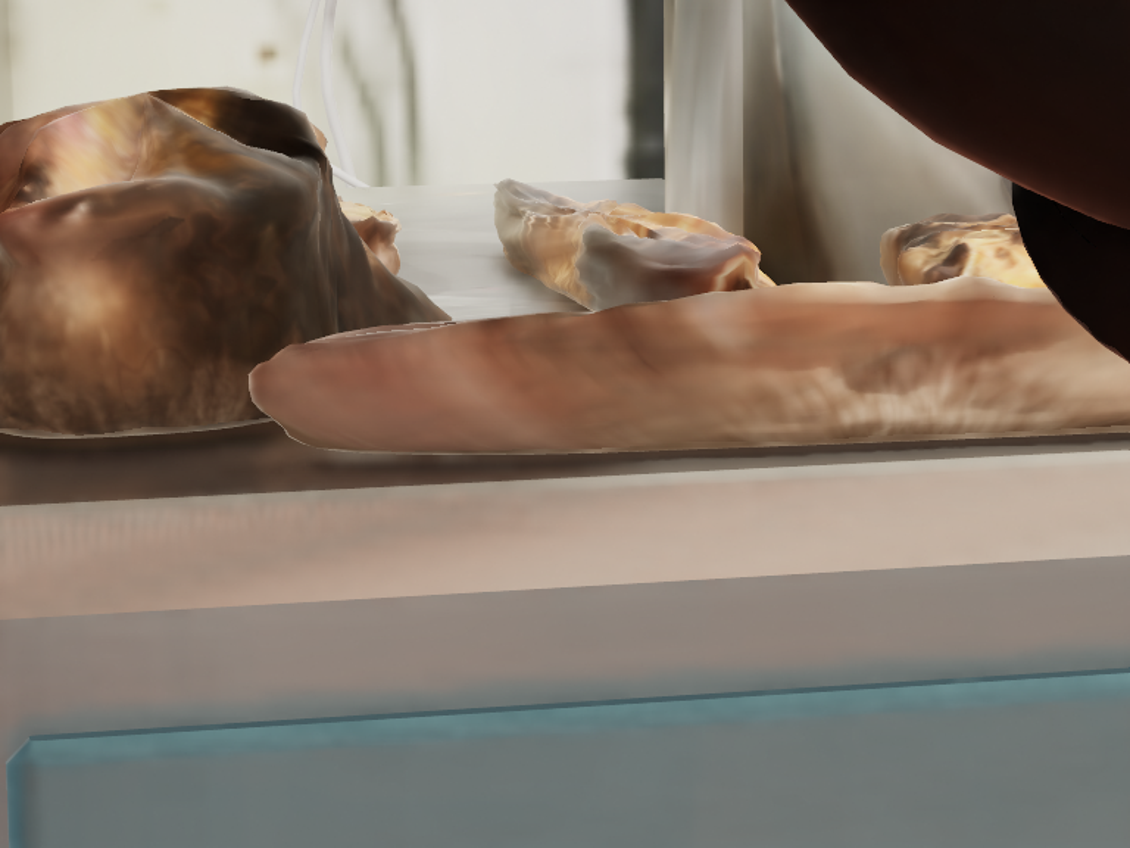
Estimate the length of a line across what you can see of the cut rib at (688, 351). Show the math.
Physical size ~ 3.8 cm
Endpoints: (686, 297), (692, 448)
Size in pixels = sqrt((692 - 686)**2 + (448 - 297)**2) = 151 px
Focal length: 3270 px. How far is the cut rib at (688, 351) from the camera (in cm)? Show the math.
Distance from the camera = focal length * physical size / size in pixels = 3270 * 3.8 / 151 = 82.3 cm
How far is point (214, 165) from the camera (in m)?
0.86
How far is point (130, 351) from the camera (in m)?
0.82
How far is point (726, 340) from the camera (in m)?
0.80
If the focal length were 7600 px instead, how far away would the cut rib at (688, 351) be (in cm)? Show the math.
Distance from the camera = focal length * physical size / size in pixels = 7600 * 3.8 / 151 = 191.3 cm
